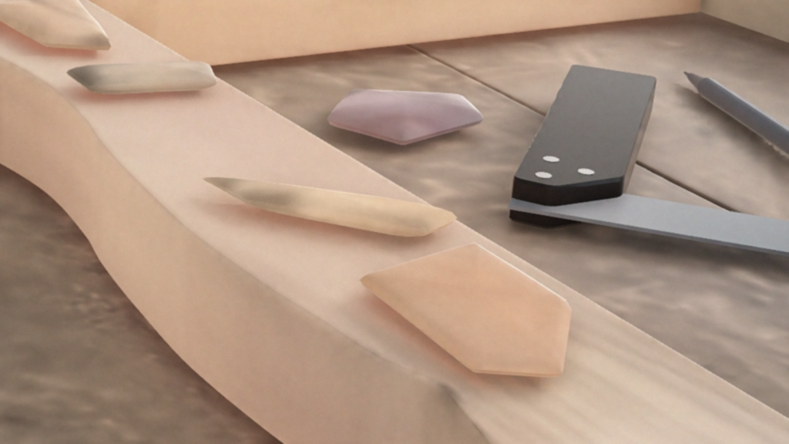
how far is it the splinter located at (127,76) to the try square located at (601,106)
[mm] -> 170 mm
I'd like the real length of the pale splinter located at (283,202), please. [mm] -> 52 mm
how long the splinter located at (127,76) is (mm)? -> 36 mm
